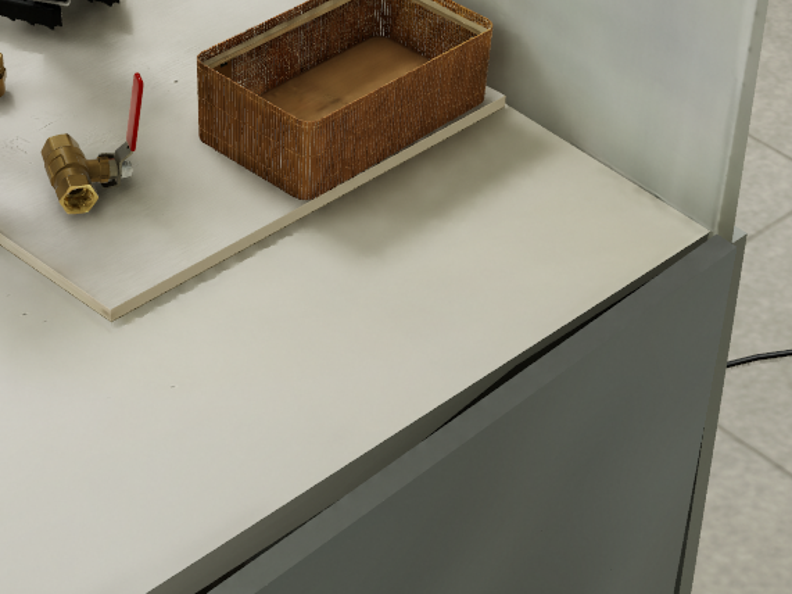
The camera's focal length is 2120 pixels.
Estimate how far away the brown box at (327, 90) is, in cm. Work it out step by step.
True size ≈ 22.9 cm
Edges: (212, 148), (479, 14)
Size in the image = √((479 − 212)² + (148 − 14)²) = 299 px
Distance from the camera = focal length × true size ÷ size in the image = 2120 × 22.9 ÷ 299 = 162.4 cm
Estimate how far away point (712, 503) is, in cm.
237.5
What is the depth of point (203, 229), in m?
1.478
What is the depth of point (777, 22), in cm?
324.3
